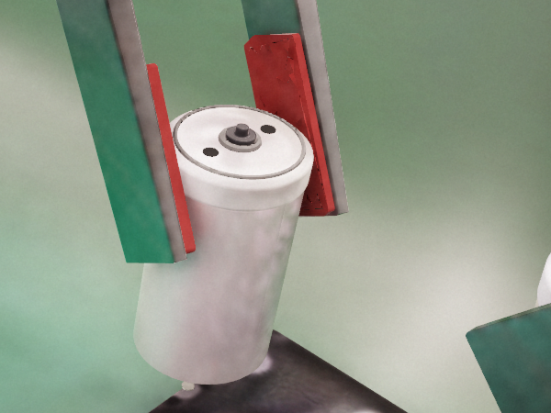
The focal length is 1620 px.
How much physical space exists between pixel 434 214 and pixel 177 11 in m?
0.145

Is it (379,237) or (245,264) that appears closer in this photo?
(245,264)

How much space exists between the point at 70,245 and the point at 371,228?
98 mm

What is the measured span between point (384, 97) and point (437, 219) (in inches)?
2.95

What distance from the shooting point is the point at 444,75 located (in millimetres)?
607

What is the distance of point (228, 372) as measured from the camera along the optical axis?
38.8 cm

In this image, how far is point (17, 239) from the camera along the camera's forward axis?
18.93 inches

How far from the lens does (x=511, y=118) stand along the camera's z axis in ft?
1.930

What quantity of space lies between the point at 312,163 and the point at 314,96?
0.058 feet

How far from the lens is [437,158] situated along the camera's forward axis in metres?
0.558

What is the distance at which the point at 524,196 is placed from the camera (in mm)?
546

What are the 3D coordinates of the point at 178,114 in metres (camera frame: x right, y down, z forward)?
(-0.033, -0.032, 0.554)

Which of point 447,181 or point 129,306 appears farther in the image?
point 447,181

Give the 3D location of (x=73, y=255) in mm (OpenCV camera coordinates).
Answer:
(-60, 15, 479)

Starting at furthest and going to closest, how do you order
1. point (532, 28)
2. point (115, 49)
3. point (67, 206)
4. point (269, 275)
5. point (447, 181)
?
point (532, 28) → point (447, 181) → point (67, 206) → point (269, 275) → point (115, 49)

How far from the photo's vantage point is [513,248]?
52.0 cm

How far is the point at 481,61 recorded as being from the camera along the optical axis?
2.036 ft
